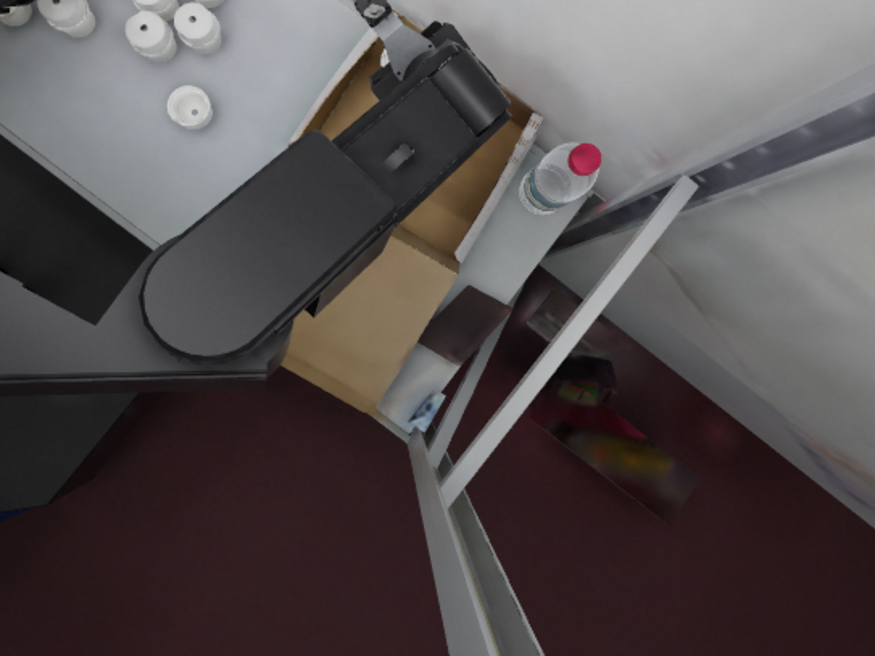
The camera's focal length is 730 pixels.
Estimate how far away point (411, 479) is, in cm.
163.8
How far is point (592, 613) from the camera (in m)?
1.661
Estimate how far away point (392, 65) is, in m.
0.698
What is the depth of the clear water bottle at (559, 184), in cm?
83.0
